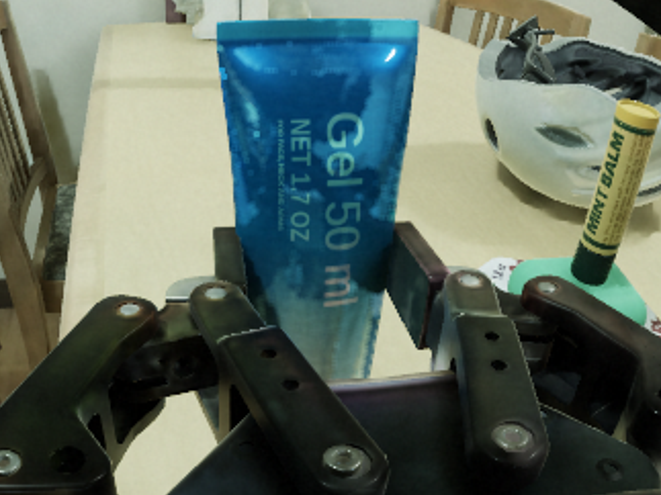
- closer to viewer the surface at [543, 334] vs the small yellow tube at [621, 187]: surface at [543, 334]
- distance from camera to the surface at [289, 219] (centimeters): 15.1
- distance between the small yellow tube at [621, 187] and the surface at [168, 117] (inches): 21.8
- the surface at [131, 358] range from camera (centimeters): 11.1
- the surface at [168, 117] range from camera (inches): 25.0
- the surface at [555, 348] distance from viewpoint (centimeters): 13.9
